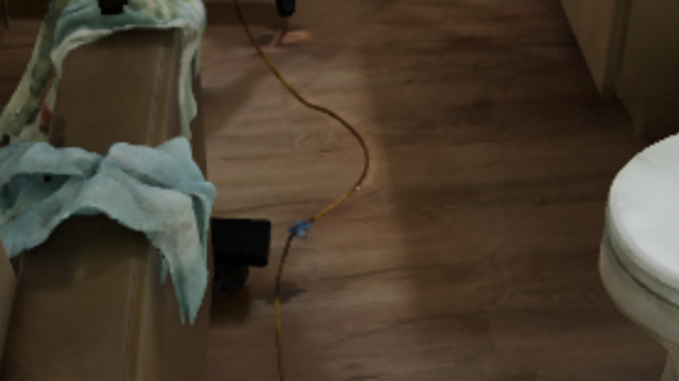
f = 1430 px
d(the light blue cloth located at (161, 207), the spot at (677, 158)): 0.73 m.
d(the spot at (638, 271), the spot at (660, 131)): 0.92 m.
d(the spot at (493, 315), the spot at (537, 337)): 0.08 m.
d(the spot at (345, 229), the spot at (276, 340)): 0.27 m.
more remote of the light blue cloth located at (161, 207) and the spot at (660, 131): The spot at (660, 131).
